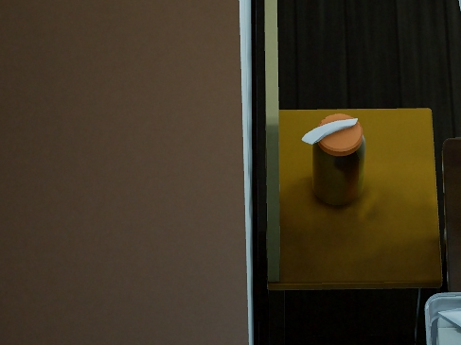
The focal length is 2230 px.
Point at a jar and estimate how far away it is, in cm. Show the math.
Location: (348, 164)
Edge pixels: (312, 163), (364, 163)
Span in pixels = 364 − 312 = 52 px
Actual span ≈ 10.5 cm
Distance from the camera = focal length × actual span ÷ span in pixels = 2230 × 10.5 ÷ 52 = 450.3 cm
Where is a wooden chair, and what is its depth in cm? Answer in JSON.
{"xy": [398, 171], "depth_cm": 459.0}
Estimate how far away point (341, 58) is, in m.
5.33
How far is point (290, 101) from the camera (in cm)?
525.0
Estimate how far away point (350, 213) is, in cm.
452.8
